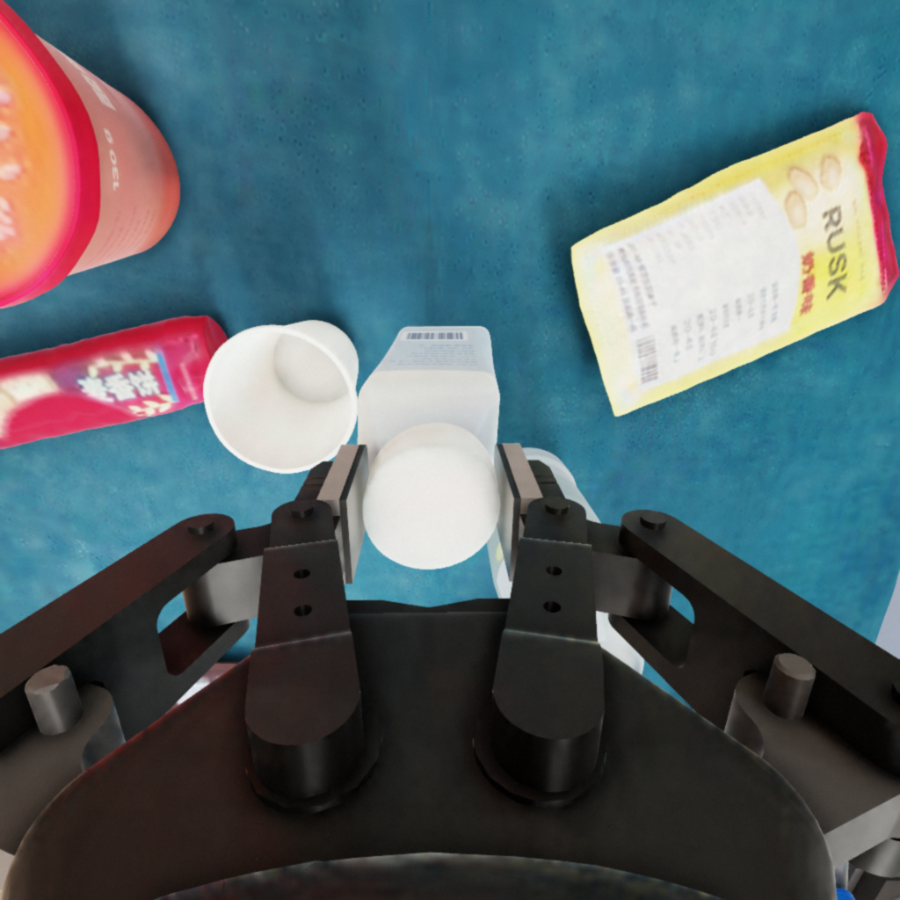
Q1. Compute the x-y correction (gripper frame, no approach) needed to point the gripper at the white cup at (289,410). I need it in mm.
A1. left by 84 / down by 33

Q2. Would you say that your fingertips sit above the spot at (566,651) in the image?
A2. yes

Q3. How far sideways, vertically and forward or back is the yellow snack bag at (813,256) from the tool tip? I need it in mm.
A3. right by 200 / up by 53 / forward by 160

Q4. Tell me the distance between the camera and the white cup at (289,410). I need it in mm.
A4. 323

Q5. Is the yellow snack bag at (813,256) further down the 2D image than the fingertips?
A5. no

